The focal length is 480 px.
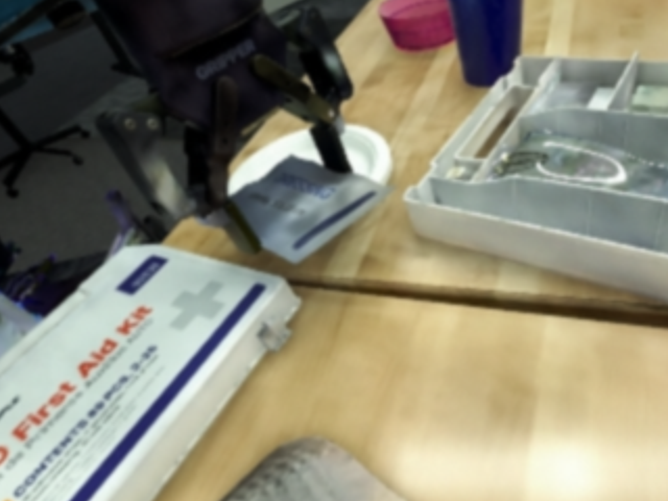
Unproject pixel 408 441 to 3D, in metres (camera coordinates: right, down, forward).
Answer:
(0.042, 0.103, 0.257)

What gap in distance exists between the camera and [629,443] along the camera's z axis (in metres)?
0.217

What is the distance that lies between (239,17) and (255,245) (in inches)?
4.83

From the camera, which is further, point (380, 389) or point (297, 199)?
point (297, 199)

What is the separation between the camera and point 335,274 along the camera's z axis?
1.208 ft

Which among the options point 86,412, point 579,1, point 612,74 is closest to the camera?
point 86,412

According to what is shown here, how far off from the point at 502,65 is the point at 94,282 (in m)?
0.429

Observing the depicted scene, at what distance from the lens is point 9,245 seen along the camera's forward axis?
982 millimetres

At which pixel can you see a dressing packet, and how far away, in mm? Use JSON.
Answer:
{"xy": [280, 218], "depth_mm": 312}

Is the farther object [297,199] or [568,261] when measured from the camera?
[297,199]

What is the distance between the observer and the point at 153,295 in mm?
371

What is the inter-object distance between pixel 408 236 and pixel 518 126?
5.14 inches

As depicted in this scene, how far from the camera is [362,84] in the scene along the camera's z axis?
59.3 centimetres

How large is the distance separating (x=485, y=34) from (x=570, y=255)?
280 millimetres

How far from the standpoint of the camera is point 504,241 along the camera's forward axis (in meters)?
0.308

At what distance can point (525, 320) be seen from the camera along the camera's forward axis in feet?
0.937

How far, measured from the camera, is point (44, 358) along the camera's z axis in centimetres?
35.8

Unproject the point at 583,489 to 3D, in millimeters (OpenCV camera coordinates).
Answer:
(119, 113, 211)
